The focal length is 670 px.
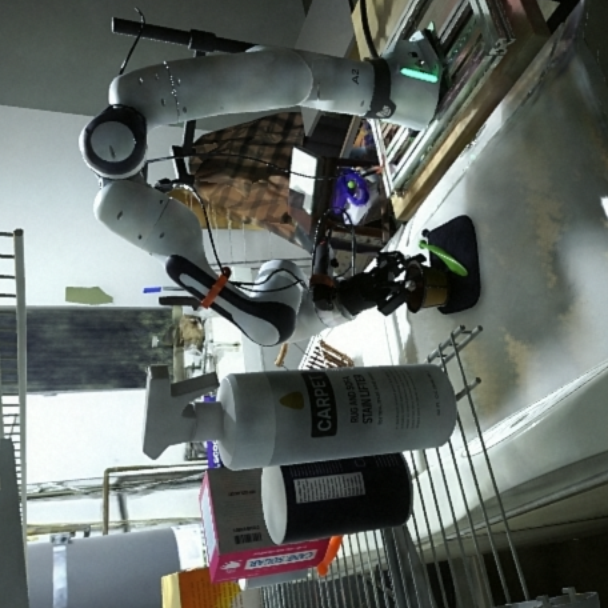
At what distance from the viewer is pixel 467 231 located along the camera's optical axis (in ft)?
3.735

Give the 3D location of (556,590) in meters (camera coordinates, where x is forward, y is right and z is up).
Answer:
(2.274, 0.853, -0.956)

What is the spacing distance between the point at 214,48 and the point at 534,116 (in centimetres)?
95.6

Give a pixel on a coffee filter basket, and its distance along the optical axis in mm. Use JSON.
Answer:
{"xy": [427, 294], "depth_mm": 1162}

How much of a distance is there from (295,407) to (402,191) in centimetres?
108.3

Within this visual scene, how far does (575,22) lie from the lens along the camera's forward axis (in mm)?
946

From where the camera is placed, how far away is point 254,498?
0.911 meters

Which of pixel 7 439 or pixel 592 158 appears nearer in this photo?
pixel 7 439

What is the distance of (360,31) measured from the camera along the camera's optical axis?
1860 millimetres

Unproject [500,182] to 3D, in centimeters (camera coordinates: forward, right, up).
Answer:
(105.6, 32.2, 19.9)

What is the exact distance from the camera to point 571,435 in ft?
2.367

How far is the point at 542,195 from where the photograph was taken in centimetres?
95.5

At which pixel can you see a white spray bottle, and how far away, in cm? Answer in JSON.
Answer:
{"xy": [350, 415], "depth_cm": 57.5}

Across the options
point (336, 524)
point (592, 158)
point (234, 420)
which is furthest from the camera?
point (592, 158)

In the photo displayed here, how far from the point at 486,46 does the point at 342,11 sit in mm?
1465

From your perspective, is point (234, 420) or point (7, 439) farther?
point (7, 439)

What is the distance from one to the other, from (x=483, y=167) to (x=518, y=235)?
0.159m

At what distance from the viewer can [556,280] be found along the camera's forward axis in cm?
92.6

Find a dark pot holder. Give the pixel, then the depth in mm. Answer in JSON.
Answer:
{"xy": [464, 294], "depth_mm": 1145}

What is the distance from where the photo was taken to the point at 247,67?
119.0cm
